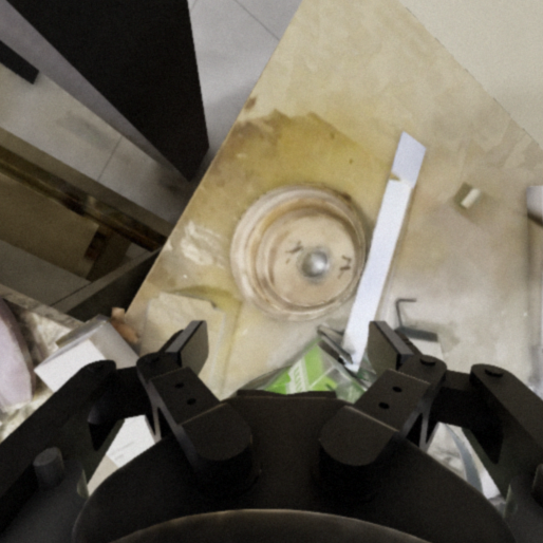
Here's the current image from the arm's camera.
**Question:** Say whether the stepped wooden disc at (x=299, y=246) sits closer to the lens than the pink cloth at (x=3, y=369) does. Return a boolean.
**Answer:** true

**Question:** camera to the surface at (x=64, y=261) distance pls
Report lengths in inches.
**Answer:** 22.9 in

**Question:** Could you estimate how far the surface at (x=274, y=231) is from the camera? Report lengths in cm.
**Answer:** 16.8 cm

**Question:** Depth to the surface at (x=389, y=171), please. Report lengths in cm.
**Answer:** 20.3 cm

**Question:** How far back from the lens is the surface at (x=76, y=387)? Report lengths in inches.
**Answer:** 3.5 in

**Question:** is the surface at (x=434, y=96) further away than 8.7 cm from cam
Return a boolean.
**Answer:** true

